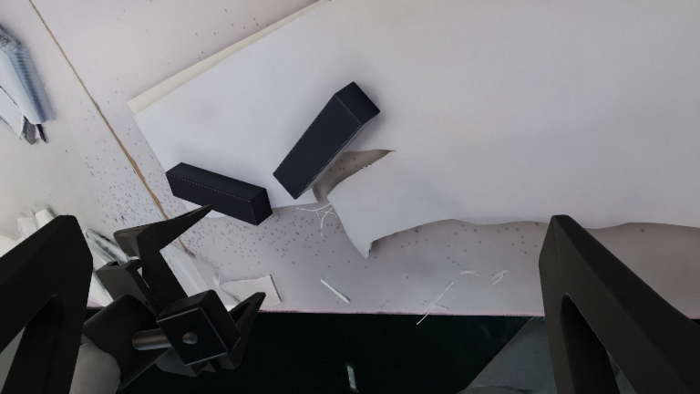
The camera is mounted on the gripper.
The image puts the small white scrap near (242, 290) at a depth of 869 mm.
The image puts the black bar near (346, 102) at a depth of 528 mm.
The image puts the point at (379, 67) at a depth of 517 mm.
The image puts the point at (677, 126) at a depth of 395 mm.
The image puts the point at (460, 337) at a depth of 1923 mm.
The image puts the point at (30, 84) at a depth of 909 mm.
The point at (110, 85) has a depth from the camera of 807 mm.
